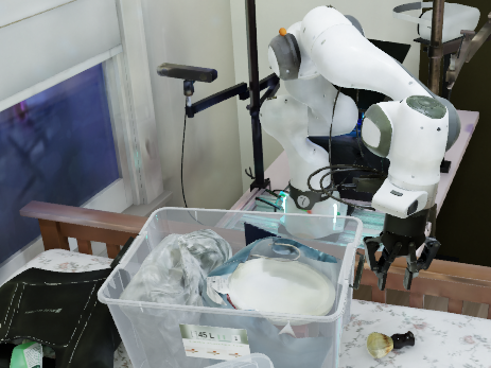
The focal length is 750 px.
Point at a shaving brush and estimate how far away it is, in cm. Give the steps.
Position in the image: (381, 349)
Endpoints: (367, 345), (414, 344)
Apparent span = sqrt((414 - 367)^2 + (345 - 344)^2) = 47 px
Physical span: about 11.4 cm
Distance = focal length * physical span / apparent span = 750 * 11.4 / 47 = 181.9 cm
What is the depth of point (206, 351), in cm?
162.0
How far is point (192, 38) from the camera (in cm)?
301.0
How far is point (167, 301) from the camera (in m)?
1.655
